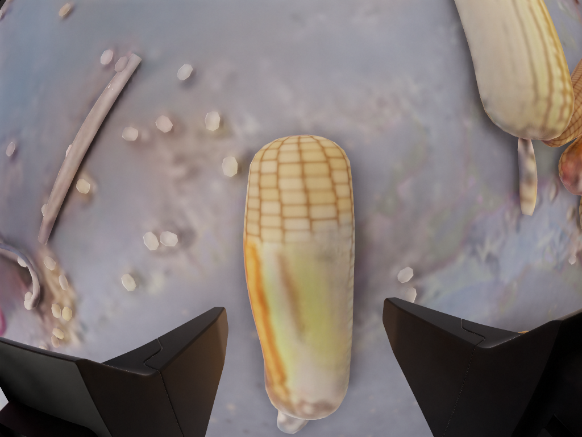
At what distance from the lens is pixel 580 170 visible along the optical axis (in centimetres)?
11.9

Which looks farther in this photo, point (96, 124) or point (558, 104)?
point (96, 124)

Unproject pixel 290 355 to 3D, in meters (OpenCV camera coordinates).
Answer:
(0.000, 0.054, 0.109)

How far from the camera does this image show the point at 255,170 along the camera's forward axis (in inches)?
4.22

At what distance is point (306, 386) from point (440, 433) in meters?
0.062

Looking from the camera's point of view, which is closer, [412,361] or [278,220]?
[412,361]

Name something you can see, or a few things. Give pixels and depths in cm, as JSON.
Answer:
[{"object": "thin dry plant strip", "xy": [74, 158], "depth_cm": 12.3}, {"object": "big pale ear", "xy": [519, 64], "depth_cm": 9.3}]

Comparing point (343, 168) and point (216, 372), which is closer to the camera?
point (216, 372)

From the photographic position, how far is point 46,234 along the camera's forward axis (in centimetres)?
12.6

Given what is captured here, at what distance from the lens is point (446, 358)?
63mm

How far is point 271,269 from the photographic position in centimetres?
10.4

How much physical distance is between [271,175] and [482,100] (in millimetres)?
119

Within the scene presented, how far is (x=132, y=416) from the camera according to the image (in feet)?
0.127

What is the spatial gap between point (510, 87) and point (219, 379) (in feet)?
0.553

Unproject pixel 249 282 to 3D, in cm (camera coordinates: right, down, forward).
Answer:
(-1.6, 2.5, 11.4)

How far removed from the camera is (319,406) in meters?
0.113

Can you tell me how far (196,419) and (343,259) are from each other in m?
0.072

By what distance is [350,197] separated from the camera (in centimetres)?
10.8
